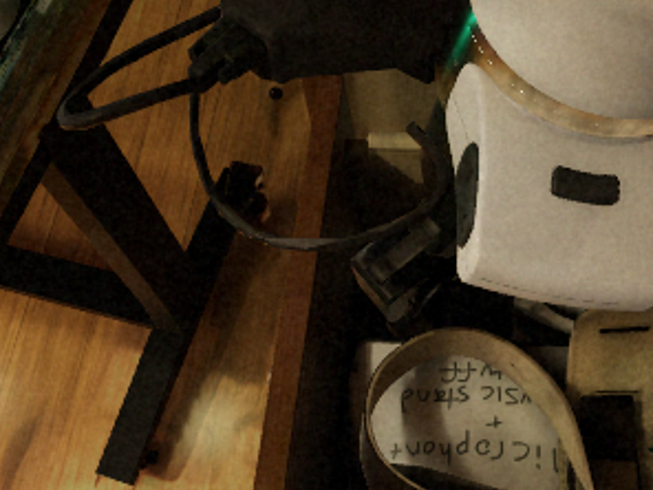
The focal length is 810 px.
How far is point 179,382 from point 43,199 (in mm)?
528

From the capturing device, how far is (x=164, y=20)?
189.1 centimetres

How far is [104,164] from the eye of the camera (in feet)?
3.46

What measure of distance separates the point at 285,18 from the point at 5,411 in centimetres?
136.4

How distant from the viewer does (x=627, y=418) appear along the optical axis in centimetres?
40.6

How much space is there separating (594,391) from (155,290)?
0.95 metres

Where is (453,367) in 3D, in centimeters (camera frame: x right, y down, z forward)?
(6.9, 6.7, 43.9)

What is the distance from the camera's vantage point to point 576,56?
0.738ft

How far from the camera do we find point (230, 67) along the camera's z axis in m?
0.29

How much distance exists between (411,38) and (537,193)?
8.7 cm

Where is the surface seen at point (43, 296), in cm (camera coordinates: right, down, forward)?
(-51.4, 9.5, 146.9)

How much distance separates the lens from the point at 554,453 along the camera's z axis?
0.41m

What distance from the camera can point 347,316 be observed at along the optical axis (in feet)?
1.82

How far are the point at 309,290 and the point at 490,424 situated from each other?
11.9cm

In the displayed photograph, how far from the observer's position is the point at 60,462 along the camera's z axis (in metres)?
1.41

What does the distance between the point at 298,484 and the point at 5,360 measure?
125.4 cm

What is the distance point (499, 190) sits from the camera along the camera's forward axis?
0.802ft

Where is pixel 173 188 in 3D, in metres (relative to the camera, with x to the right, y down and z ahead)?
(-0.312, -0.113, 1.659)
